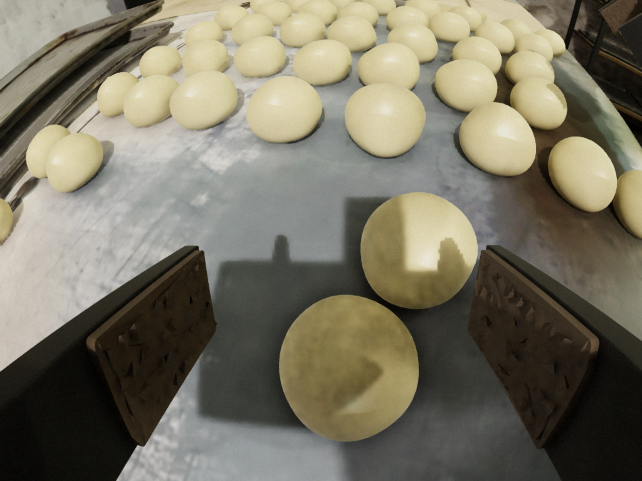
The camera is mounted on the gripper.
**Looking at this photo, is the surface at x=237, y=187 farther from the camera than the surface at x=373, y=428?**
Yes

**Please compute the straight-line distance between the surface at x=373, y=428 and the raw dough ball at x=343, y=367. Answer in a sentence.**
That's roughly 28 mm.

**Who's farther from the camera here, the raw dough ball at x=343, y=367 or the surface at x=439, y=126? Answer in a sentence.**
The surface at x=439, y=126 is farther.

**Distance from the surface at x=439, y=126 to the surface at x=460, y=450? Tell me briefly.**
Close to 224 mm.

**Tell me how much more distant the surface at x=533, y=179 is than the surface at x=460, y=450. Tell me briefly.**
87 mm behind.

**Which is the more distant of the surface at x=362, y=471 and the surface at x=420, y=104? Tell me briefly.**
The surface at x=420, y=104, by depth.

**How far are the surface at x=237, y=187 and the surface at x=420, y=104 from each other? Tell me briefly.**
Roughly 136 mm in a straight line.

